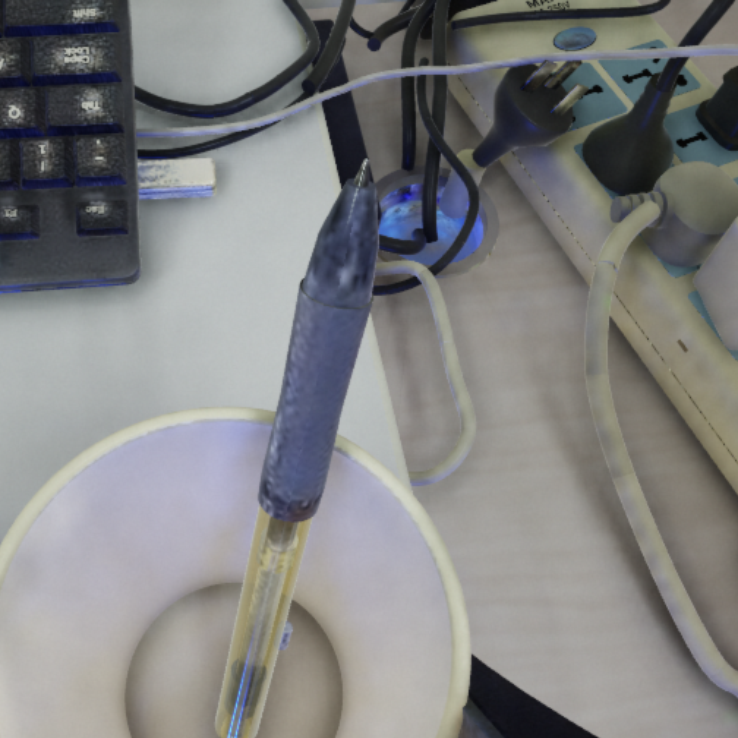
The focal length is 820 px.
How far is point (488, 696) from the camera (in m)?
0.12
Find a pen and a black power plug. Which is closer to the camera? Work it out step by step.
Pen: at (270, 564), depth ≈ 14.4 cm
Black power plug: at (538, 119), depth ≈ 33.4 cm
Comparison: 14.4 < 33.4
Closer: pen
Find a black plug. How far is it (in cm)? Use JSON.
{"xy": [639, 145], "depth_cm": 33.3}
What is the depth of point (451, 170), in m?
0.39
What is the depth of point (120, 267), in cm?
28.4
